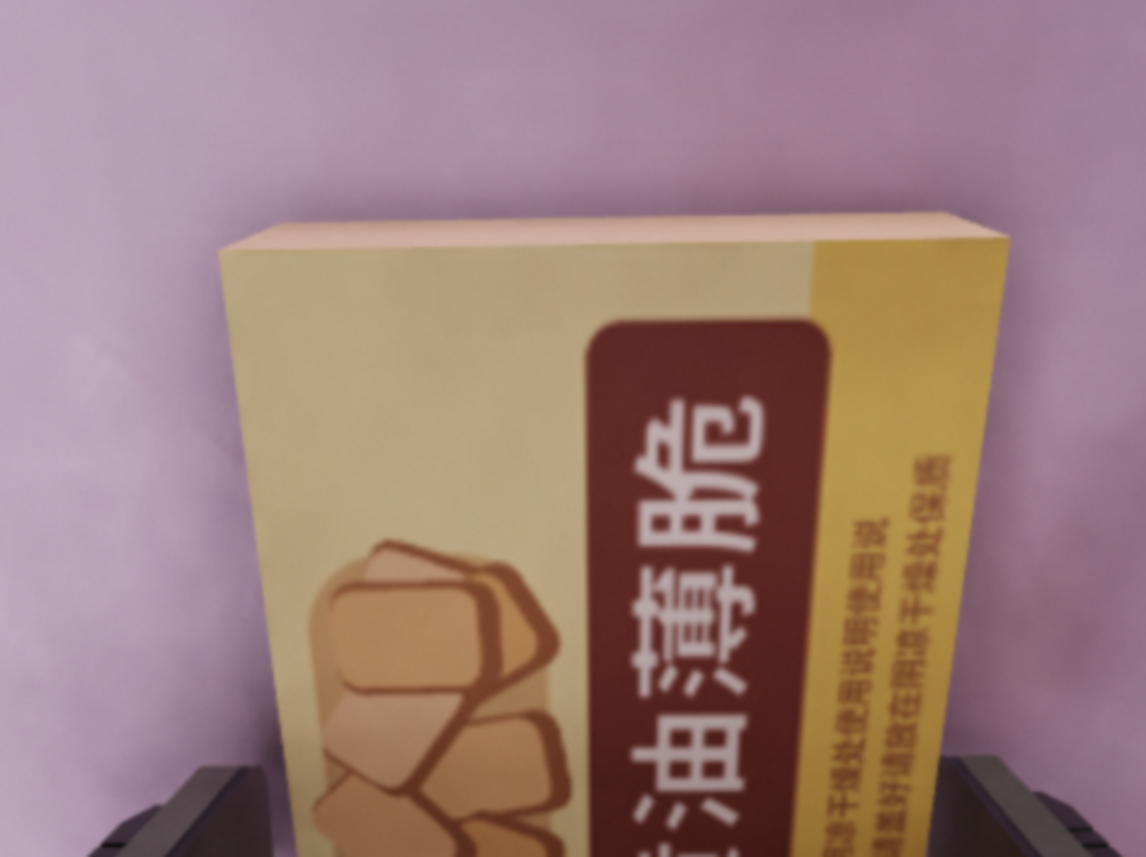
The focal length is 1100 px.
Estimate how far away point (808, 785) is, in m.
0.124
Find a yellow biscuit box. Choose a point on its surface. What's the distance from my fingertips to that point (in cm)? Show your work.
Where the fingertips would meet: at (603, 810), depth: about 14.8 cm
Yellow biscuit box: at (609, 657), depth: about 11.7 cm
Forward = object depth - fingertip depth = 11.7 - 14.8 = -3.1 cm
Right of the fingertips: about 0.2 cm
Down from the fingertips: about -2.3 cm
Distance = sqrt(forward^2 + right^2 + down^2) = sqrt((-3.1)^2 + 0.2^2 + (-2.3)^2) = 3.9 cm
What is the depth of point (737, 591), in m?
0.115
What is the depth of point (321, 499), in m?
0.109
